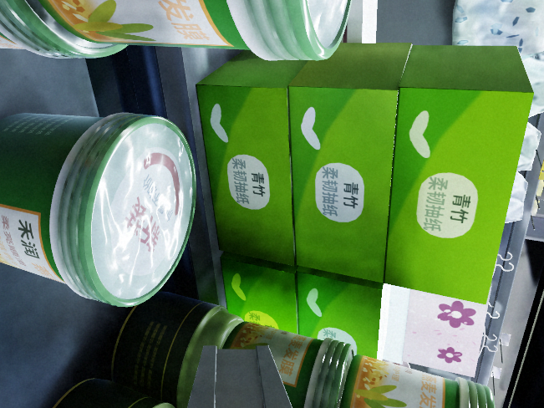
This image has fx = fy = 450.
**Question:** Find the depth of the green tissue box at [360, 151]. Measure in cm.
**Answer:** 36.6

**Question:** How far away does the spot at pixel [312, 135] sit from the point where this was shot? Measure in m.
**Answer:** 0.370

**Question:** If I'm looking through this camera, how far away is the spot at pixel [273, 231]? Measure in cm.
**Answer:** 43.8

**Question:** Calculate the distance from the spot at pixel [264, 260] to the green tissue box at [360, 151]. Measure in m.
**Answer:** 0.169

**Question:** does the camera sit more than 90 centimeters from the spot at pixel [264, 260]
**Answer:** no

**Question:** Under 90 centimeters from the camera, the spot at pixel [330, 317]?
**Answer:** yes

